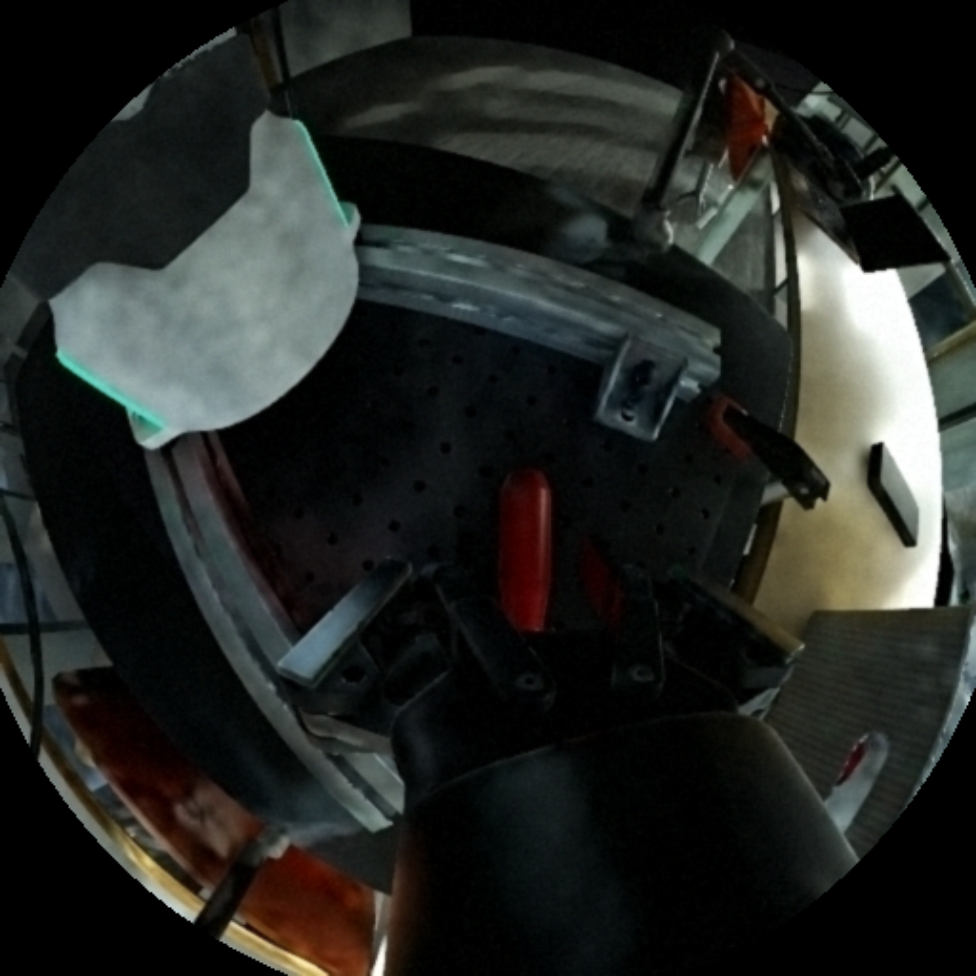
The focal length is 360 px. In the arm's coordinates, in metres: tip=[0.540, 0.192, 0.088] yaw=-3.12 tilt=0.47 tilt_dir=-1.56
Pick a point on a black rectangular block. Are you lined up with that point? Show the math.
Black rectangular block: at (898, 511)
Spot straight below the gripper: (522, 550)
Offset right in the picture ≈ 0.439 m
Offset up in the picture ≈ 0.026 m
Picture right, in the arm's axes = (cos(yaw), sin(yaw)) = (cos(-3.12), sin(-3.12)) = (-1.000, -0.022)
Picture up, in the arm's axes = (-sin(yaw), cos(yaw)) = (0.022, -1.000)
Move = offset right * picture right + offset up * picture up = 0.439 * (-1.000, -0.022) + 0.026 * (0.022, -1.000) = (-0.438, -0.036) m
Target = tip + move = (0.540, 0.192) + (-0.438, -0.036) = (0.102, 0.156) m
Length of the move = sqrt((-0.438)^2 + (-0.036)^2) = 0.439 m
Lined up (within 0.02 m)? 0.439 >= 0.02, so no
